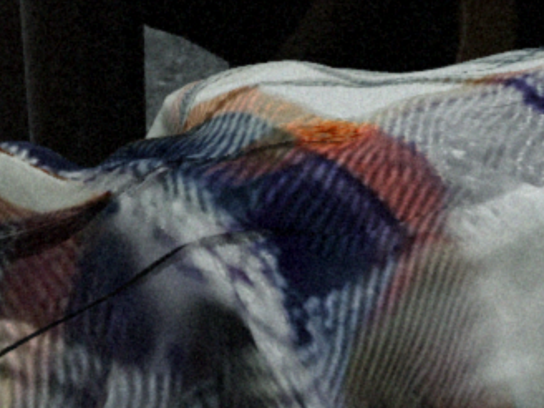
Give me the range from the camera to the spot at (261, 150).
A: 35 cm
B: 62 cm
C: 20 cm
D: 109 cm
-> A
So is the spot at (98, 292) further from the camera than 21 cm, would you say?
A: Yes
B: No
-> A
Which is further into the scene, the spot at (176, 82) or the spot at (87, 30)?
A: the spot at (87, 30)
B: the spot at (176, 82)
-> B
